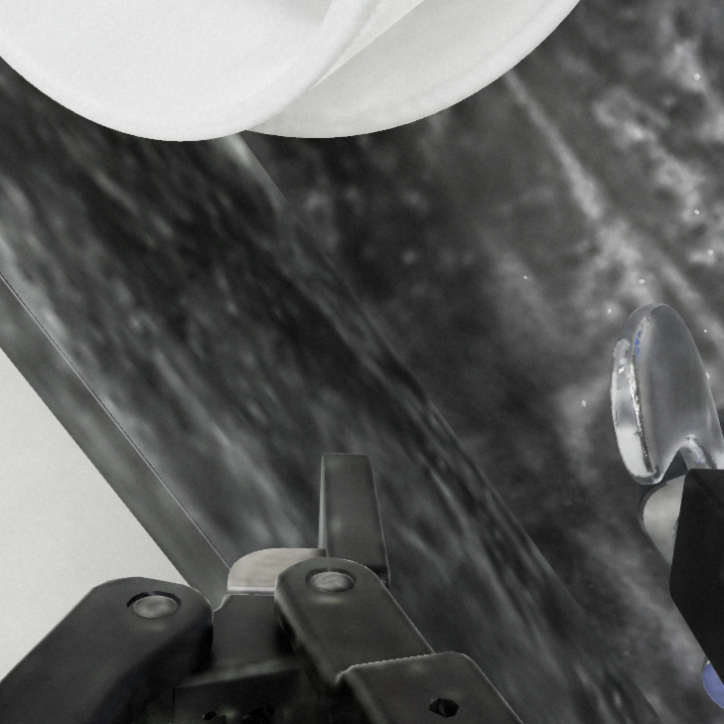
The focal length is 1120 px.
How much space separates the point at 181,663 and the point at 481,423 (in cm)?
20.7

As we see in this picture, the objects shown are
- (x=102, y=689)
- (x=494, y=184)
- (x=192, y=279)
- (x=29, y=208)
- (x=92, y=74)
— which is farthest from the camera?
(x=494, y=184)

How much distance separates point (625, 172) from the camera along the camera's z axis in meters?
0.26

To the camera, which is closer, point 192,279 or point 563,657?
point 192,279

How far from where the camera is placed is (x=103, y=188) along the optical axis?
9.62 inches

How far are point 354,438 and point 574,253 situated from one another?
0.231 feet

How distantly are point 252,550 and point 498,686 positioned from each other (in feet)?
0.28

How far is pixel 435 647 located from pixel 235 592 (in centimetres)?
14.7

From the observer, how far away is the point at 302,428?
0.862ft

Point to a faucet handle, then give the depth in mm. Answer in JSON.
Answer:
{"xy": [647, 346], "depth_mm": 174}

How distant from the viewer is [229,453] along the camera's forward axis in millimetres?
240

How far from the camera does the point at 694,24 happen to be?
0.24 meters

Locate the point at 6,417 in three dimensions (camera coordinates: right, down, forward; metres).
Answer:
(-0.069, 0.011, 0.215)

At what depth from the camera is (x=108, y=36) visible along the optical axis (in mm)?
187

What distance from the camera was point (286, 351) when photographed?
0.27m

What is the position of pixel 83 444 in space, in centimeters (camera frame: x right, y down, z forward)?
(-5.7, 1.7, 22.5)

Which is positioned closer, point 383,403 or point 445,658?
point 445,658

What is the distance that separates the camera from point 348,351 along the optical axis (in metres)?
0.29
